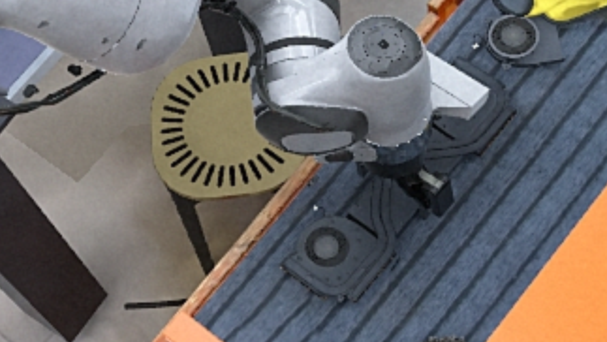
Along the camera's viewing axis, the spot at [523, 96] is 1.50 m out.
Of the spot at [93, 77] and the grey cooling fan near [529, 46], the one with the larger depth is the grey cooling fan near [529, 46].
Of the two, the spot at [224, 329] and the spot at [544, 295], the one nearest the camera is the spot at [544, 295].
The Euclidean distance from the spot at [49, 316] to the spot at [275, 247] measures 0.76 m.
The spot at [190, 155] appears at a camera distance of 1.91 m.
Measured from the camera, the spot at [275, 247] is 1.45 m away.
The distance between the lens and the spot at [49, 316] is 2.08 m.
